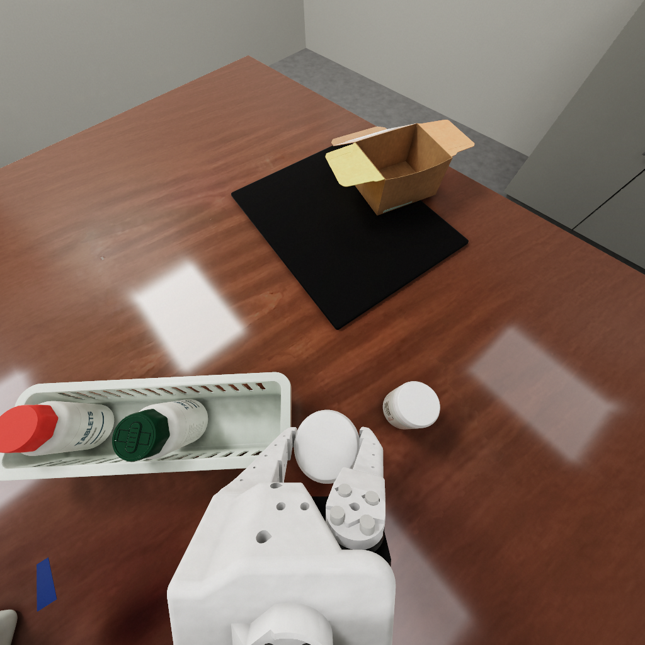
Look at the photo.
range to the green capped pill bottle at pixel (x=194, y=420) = 24.7 cm
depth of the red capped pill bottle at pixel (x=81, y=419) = 23.9 cm
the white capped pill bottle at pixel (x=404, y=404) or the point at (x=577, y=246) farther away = The point at (x=577, y=246)
